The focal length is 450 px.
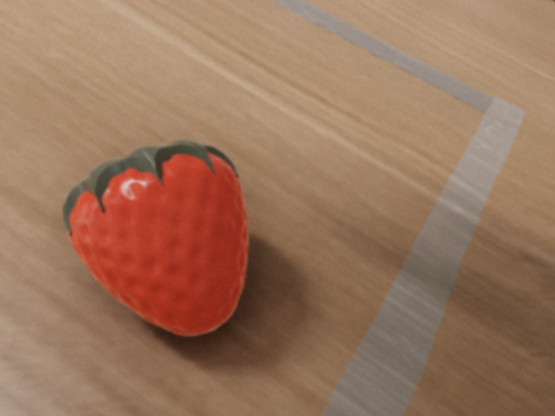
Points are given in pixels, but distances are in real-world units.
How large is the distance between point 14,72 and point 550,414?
22.1 centimetres

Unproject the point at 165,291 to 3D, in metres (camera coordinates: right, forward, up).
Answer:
(-0.025, 0.104, -0.019)

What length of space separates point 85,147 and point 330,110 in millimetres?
104

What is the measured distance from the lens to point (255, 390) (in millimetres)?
118

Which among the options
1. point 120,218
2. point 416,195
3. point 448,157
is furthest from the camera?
point 448,157

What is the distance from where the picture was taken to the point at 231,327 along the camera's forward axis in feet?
0.421

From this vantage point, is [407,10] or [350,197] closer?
[350,197]

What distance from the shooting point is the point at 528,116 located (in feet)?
0.798

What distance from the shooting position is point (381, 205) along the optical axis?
0.172 m

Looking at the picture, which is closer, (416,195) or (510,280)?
(510,280)

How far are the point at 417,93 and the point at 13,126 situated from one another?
183 millimetres

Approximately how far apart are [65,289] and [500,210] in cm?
16.4

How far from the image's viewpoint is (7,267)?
0.424 ft

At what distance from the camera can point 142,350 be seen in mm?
120

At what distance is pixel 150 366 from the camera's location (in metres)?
0.118

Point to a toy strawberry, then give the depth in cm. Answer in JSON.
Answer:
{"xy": [189, 258], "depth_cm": 10.3}

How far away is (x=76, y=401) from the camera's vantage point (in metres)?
0.110

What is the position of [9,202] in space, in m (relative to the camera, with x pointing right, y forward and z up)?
(-0.079, 0.143, 0.001)
